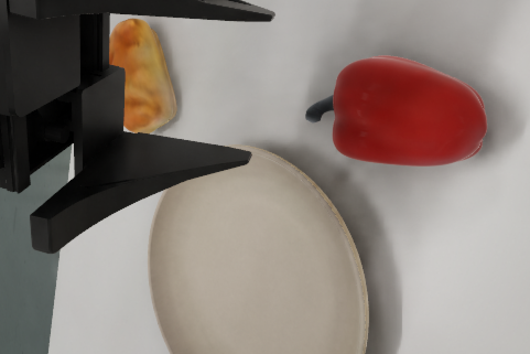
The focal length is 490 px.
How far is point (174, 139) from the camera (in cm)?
28.7
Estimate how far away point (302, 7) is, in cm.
35.9
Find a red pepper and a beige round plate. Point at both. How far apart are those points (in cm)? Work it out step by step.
Red pepper: at (423, 102), depth ≈ 25.2 cm
Beige round plate: at (271, 264), depth ≈ 38.4 cm
Gap across the image ≈ 12.5 cm
Depth gap = 38.4 - 25.2 = 13.2 cm
Straight-line distance = √(gap across the image² + depth gap²) = √(12.5² + 13.2²) = 18.2 cm
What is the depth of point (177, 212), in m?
0.45
